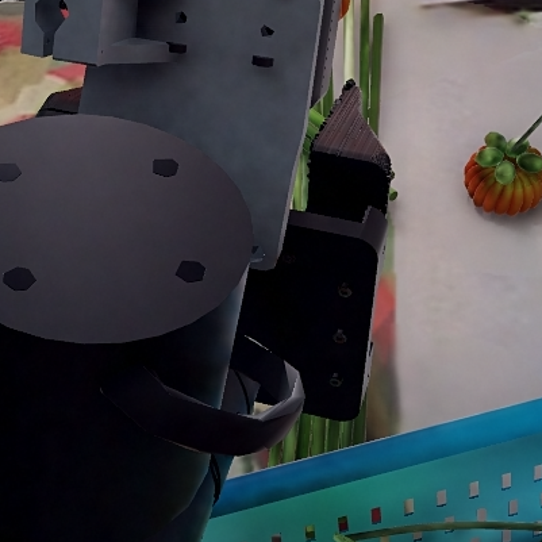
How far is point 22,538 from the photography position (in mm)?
249

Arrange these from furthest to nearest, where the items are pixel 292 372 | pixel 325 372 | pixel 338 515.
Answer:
pixel 338 515 > pixel 325 372 > pixel 292 372

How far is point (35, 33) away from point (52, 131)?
51 mm

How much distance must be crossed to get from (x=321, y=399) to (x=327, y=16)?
0.11m

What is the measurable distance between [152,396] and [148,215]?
0.112ft

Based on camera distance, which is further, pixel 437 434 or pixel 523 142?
pixel 523 142

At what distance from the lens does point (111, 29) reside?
0.29m

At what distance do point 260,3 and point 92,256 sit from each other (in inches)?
3.86

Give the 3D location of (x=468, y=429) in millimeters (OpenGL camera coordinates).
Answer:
(57, -46, -409)

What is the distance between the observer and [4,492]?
0.24 meters

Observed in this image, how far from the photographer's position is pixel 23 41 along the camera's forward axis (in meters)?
0.29

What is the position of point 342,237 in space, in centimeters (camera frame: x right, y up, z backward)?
(1.7, 0.8, -33.1)

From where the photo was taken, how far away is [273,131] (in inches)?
12.16

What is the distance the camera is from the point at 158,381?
8.60 inches

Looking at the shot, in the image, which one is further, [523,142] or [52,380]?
[523,142]

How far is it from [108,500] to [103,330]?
0.04 meters

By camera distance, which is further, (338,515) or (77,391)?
(338,515)

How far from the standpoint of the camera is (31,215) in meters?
0.23

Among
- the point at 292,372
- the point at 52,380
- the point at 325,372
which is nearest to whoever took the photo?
the point at 52,380

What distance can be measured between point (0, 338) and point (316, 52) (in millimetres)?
121

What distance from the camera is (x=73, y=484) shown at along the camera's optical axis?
23.7cm

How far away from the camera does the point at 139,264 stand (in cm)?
22.6

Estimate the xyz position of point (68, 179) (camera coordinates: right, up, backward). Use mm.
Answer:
(-35, 16, -238)
